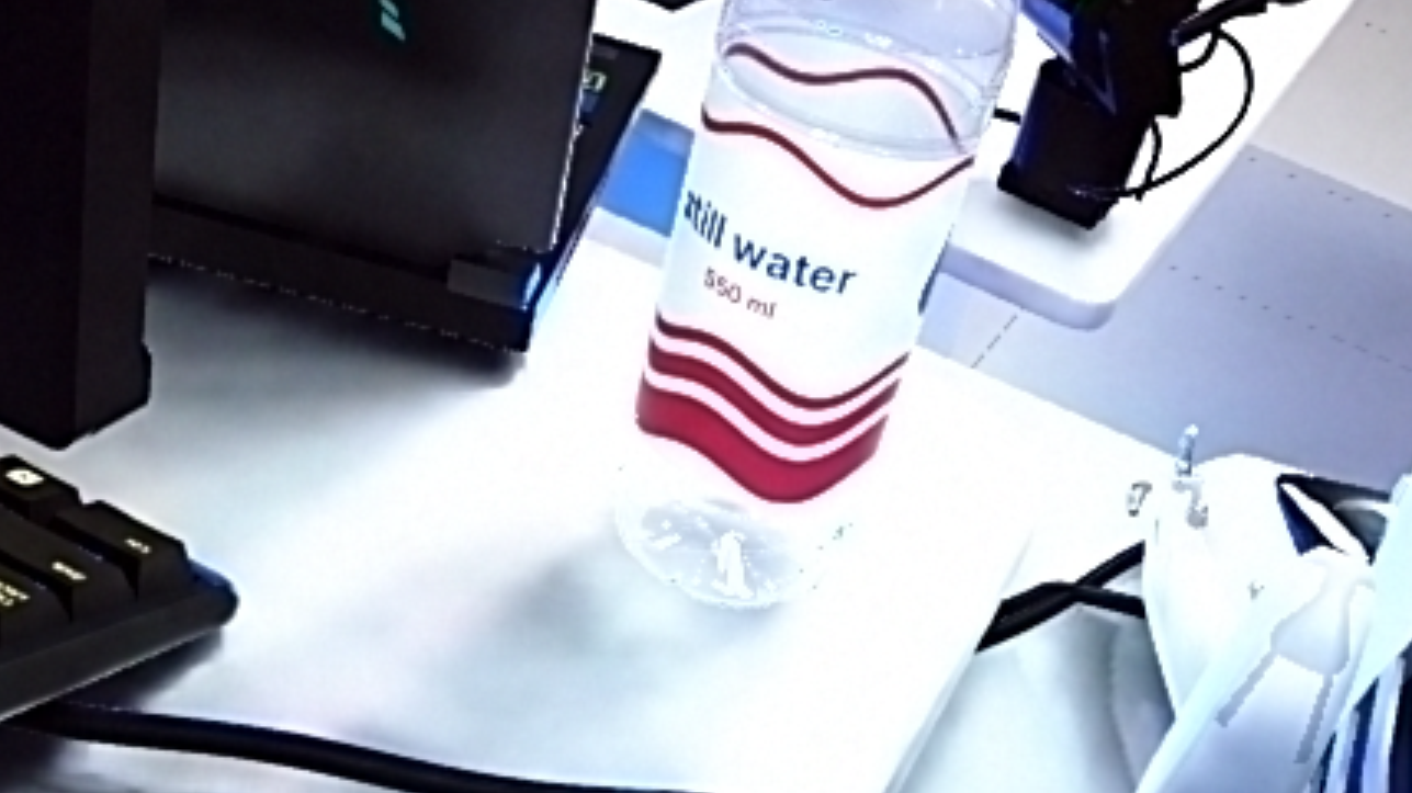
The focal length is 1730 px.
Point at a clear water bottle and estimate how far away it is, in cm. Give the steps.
Position in the image: (784, 274)
Edge pixels: (695, 131), (957, 215)
Size in pixels = sqrt((957 - 695)**2 + (215 - 131)**2) = 275 px
Real size ~ 6.2 cm
Depth = focal length * real size / size in pixels = 1730 * 6.2 / 275 = 39.0 cm
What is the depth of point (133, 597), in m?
0.358
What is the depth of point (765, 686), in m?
0.424
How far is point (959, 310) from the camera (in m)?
1.527
